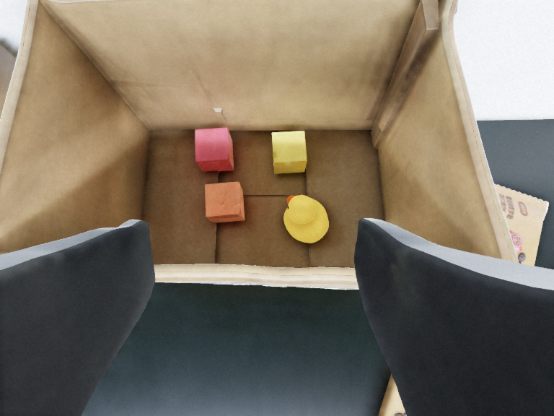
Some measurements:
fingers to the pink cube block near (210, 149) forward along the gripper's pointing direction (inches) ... 9
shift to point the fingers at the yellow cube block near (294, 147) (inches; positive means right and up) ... 1, 0
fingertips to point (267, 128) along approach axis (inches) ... 11
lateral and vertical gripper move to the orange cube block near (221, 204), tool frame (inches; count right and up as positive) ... -2, -2
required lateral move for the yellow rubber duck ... right
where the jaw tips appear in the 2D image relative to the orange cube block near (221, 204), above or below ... below
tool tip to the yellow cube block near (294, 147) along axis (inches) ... 9
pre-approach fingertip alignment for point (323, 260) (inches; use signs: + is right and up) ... 2, -4
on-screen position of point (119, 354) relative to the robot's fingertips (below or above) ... below
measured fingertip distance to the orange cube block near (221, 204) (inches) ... 9
